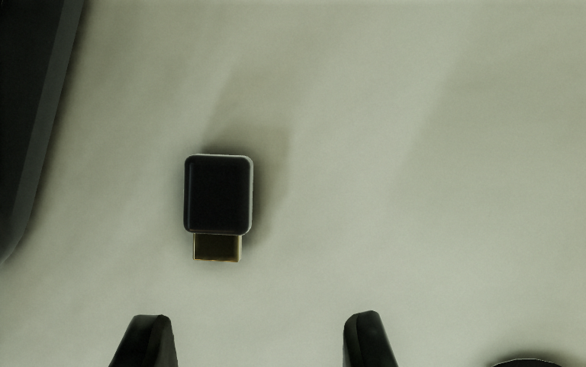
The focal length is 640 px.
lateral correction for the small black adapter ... Left
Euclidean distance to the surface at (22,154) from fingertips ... 8.5 cm
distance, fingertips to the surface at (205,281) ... 5.4 cm
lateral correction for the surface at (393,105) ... Right
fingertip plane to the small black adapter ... 4.6 cm
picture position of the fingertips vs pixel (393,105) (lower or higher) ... Lower
